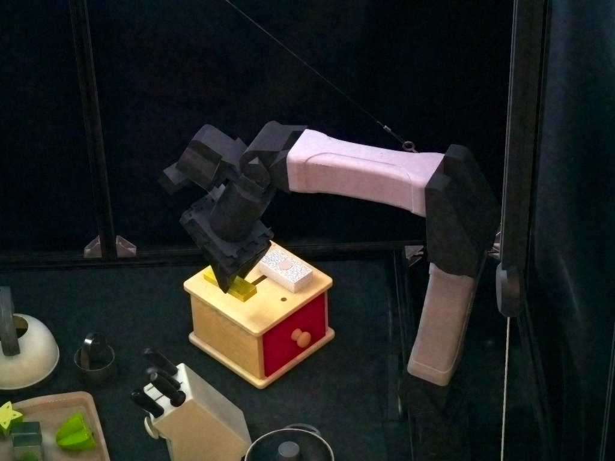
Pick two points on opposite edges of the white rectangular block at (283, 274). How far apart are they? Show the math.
Actual span ≈ 4.2 cm
Edge pixels: (278, 283), (294, 258)
Span in pixels = √((294 − 278)² + (283 − 258)²) = 30 px
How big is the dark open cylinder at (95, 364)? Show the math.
Actual span ≈ 8.2 cm
Edge pixels: (91, 331), (98, 387)
Span in pixels = √((98 − 91)² + (387 − 331)²) = 56 px
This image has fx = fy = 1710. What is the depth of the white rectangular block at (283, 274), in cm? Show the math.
Distance = focal length × actual span ÷ span in pixels = 1710 × 4.2 ÷ 30 = 239.4 cm
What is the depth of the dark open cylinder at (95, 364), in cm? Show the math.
Distance = focal length × actual span ÷ span in pixels = 1710 × 8.2 ÷ 56 = 250.4 cm
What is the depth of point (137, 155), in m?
2.468
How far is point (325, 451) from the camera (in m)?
2.192
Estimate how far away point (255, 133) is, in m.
2.449
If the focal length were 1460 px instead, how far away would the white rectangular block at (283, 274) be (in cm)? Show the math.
Distance = focal length × actual span ÷ span in pixels = 1460 × 4.2 ÷ 30 = 204.4 cm
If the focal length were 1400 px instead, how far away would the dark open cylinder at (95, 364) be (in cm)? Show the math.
Distance = focal length × actual span ÷ span in pixels = 1400 × 8.2 ÷ 56 = 205.0 cm
